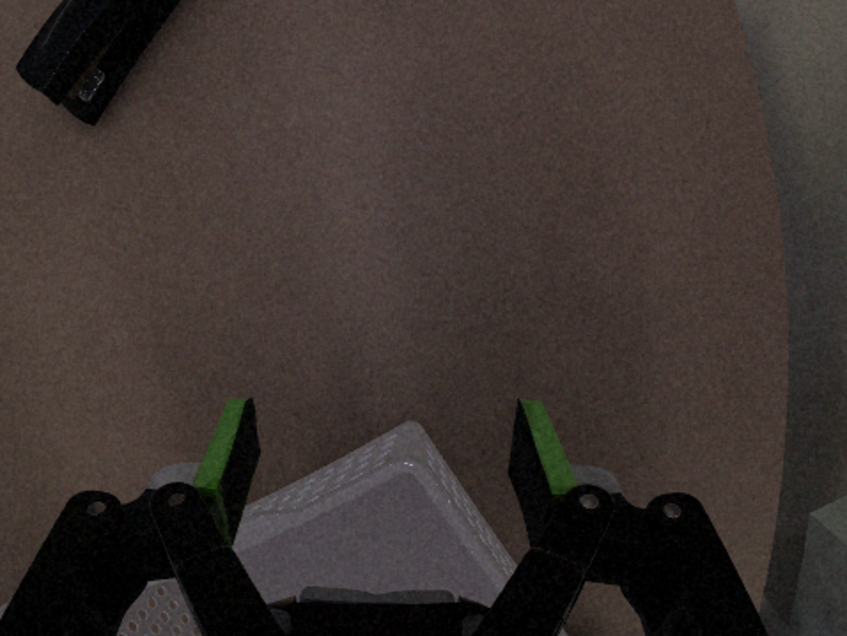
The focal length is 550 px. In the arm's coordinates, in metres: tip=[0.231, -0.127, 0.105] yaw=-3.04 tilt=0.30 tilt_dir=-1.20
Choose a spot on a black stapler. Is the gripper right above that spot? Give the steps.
Black stapler: at (64, 71)
Spot straight below the gripper: (401, 335)
Gap right in the picture ~ -0.159 m
Gap up in the picture ~ 0.130 m
Picture right, in the arm's axes = (cos(yaw), sin(yaw)) = (cos(-3.04), sin(-3.04)) = (-0.995, -0.101)
Picture up, in the arm's axes = (-sin(yaw), cos(yaw)) = (0.101, -0.995)
Move = gap right * picture right + gap up * picture up = -0.159 * (-0.995, -0.101) + 0.130 * (0.101, -0.995) = (0.171, -0.113) m
New position = tip + move = (0.231, -0.127) + (0.171, -0.113) = (0.402, -0.240) m
Distance to move = sqrt(0.171**2 + (-0.113)**2) = 0.205 m
Lined up (within 0.02 m)? 0.205 >= 0.02, so no
